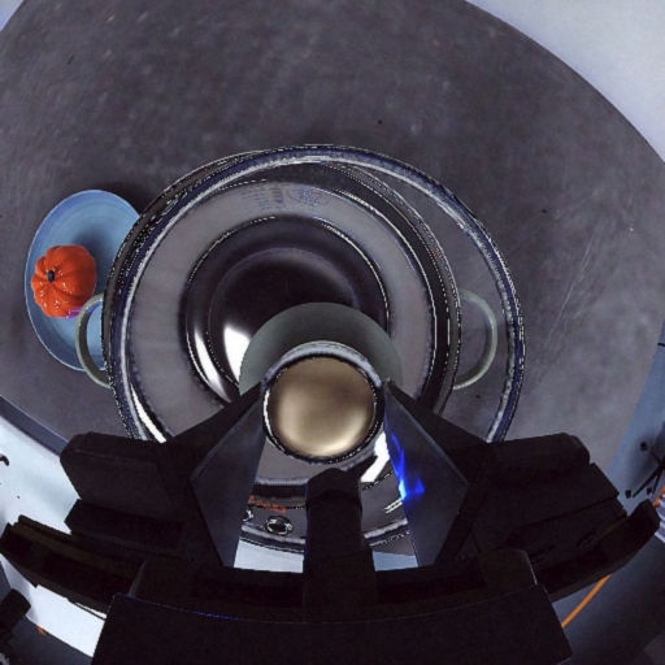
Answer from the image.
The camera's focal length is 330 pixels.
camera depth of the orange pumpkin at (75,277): 0.252m.
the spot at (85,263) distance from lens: 0.264m.
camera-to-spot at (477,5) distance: 0.277m.
